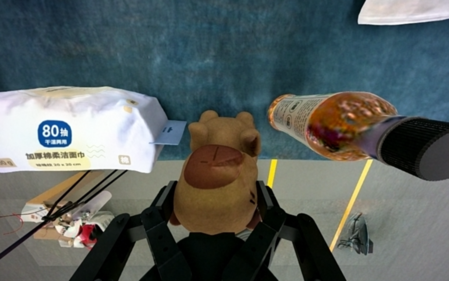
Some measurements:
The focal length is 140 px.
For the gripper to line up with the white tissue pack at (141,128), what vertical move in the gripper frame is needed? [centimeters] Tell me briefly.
Jog 6 cm up.
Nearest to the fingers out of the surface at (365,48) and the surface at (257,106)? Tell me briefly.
It would be the surface at (257,106).
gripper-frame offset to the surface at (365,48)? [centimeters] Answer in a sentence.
It's 25 cm right, 17 cm up and 14 cm forward in the gripper's frame.
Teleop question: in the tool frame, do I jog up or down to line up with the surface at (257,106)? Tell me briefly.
Go up.
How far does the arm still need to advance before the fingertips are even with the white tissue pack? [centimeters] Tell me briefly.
The white tissue pack is 3 cm ahead.
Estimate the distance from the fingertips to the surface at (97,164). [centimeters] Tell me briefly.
The surface at (97,164) is 15 cm away.
